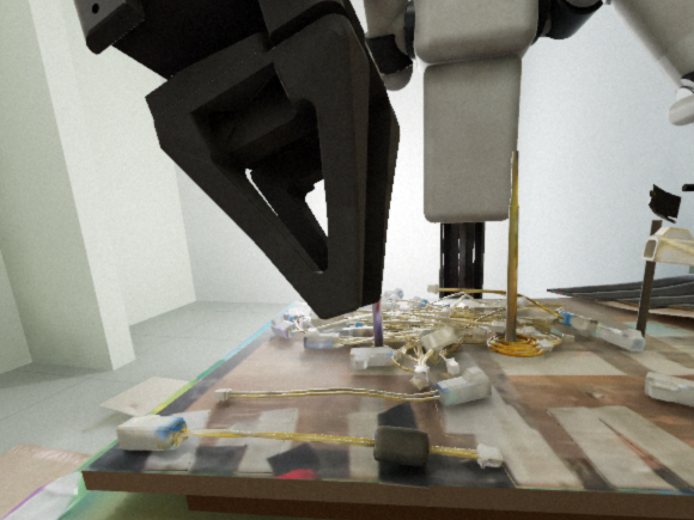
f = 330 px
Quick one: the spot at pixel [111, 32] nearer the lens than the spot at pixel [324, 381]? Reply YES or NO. YES
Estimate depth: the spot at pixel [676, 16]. around 419 millimeters
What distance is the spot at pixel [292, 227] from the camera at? around 143 millimeters
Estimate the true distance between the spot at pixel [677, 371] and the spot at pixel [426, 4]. around 622 millimeters
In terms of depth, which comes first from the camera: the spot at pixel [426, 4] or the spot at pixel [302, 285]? the spot at pixel [302, 285]
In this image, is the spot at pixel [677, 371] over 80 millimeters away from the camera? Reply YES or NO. YES
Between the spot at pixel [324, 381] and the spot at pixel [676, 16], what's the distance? around 625 millimeters
